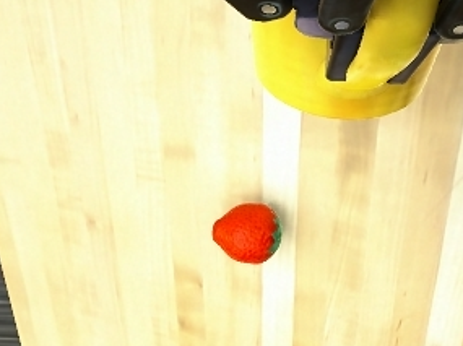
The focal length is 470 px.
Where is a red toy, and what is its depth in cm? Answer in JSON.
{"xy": [246, 236], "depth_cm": 31.8}
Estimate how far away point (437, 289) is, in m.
0.35
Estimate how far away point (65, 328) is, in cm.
45.9
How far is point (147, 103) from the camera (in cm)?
34.5
